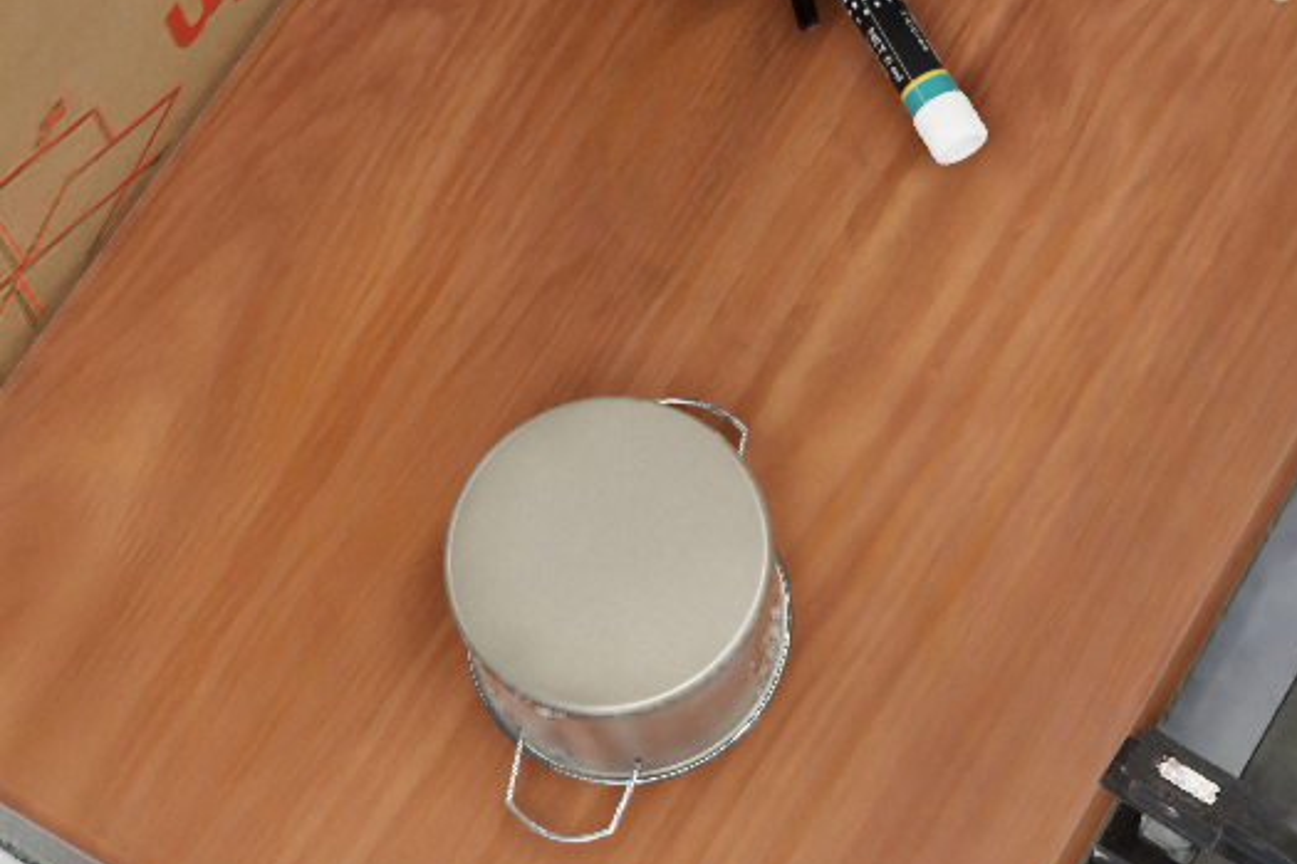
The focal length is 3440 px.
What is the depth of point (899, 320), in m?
1.039
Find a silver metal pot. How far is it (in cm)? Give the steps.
Location: (637, 610)
Edges: (568, 404), (668, 779)
Apparent size = √((668 - 568)² + (779 - 404)²) = 388 px
Actual size ≈ 11.5 cm
Distance = focal length · actual size / apparent size = 3440 · 11.5 / 388 = 102.0 cm
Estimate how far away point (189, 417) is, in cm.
102.7
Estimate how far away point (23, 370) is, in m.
1.034
